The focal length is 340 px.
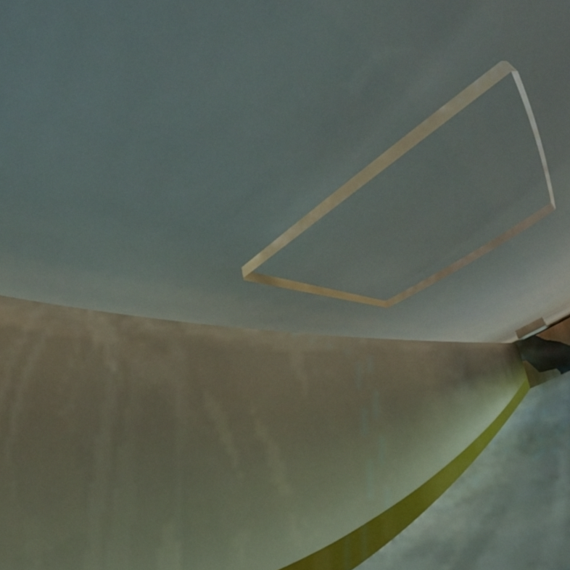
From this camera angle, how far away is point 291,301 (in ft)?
0.583

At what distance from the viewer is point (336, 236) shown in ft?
0.422

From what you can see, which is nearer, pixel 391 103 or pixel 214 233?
pixel 391 103

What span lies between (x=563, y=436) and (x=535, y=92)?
38.7 cm

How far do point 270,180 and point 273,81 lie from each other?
0.032m

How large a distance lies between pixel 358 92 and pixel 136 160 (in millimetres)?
56

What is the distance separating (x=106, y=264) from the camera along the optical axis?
11.1cm

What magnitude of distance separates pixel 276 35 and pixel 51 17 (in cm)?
4.3

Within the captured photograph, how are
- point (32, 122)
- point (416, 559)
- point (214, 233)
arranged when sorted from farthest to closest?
point (416, 559), point (214, 233), point (32, 122)

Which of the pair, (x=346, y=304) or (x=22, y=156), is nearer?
(x=22, y=156)

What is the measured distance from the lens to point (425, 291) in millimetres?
215

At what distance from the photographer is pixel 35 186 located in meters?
0.070

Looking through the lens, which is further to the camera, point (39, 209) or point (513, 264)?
point (513, 264)

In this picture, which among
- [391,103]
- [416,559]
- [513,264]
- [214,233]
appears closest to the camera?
[391,103]

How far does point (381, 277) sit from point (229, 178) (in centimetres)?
11.1

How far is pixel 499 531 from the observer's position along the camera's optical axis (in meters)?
0.151

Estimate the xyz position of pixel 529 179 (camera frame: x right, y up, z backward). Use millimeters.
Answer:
(107, 44, -119)

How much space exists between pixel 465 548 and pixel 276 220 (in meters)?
0.220

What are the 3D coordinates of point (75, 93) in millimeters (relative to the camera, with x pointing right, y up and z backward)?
(-42, 39, -53)

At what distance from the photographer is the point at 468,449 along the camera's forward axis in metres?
0.367

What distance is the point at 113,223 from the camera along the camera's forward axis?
0.093 m

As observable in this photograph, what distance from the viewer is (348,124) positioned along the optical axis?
80 mm

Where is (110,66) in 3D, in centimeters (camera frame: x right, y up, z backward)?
(-3.3, 4.2, -5.1)
